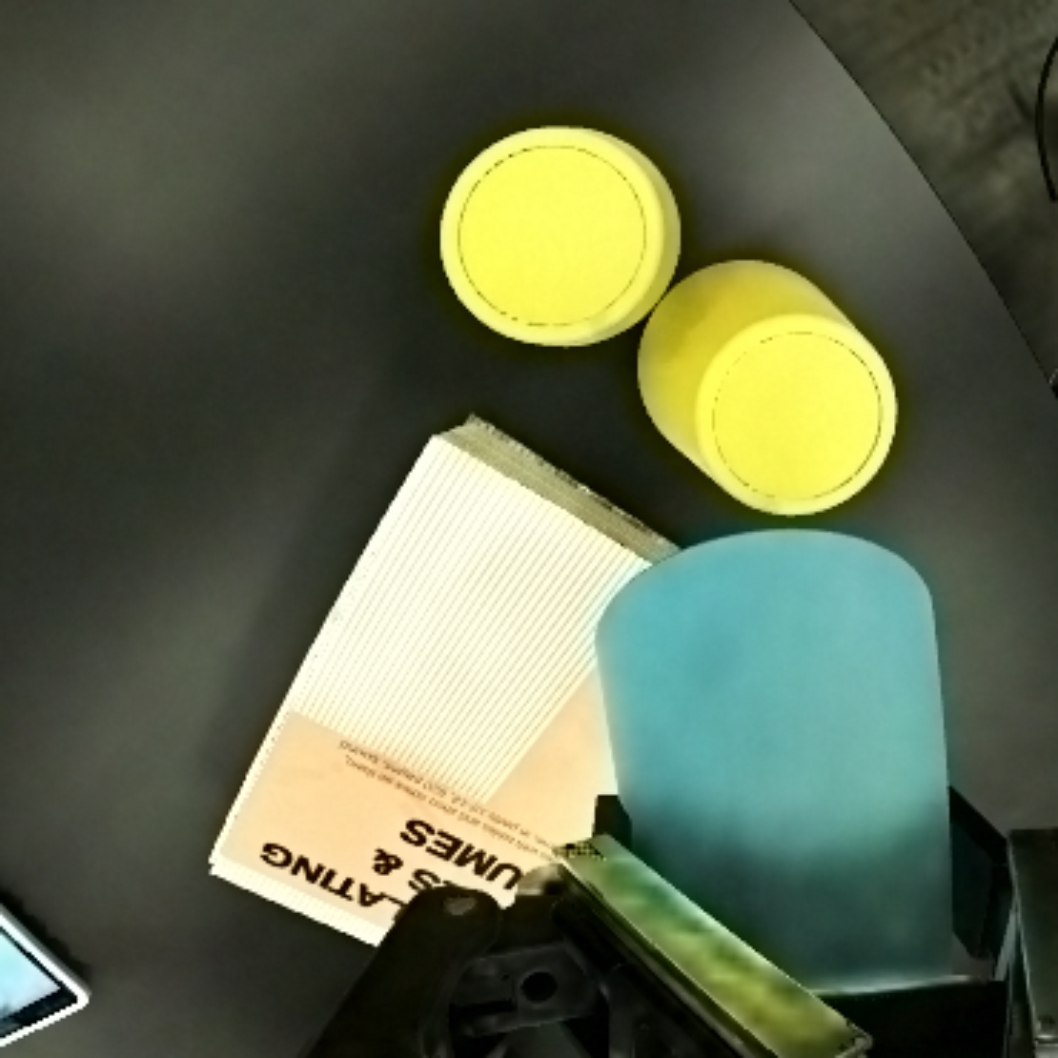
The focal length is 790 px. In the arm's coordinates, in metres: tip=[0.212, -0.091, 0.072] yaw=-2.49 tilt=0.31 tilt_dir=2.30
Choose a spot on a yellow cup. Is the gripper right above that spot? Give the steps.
Yellow cup: at (573, 261)
Spot straight below the gripper: (697, 550)
Offset right in the image: about -0.044 m
Offset up in the image: about 0.112 m
Image right, in the arm's axes = (cos(yaw), sin(yaw)) = (cos(-2.49), sin(-2.49)) = (-0.795, -0.606)
Image up, in the arm's axes = (-sin(yaw), cos(yaw)) = (0.606, -0.795)
Move = offset right * image right + offset up * image up = -0.044 * (-0.795, -0.606) + 0.112 * (0.606, -0.795) = (0.103, -0.062) m
Target = tip + move = (0.212, -0.091) + (0.103, -0.062) = (0.315, -0.153) m
Distance to move = sqrt(0.103^2 + (-0.062)^2) = 0.120 m
Lined up (within 0.02 m)? 0.120 >= 0.02, so no
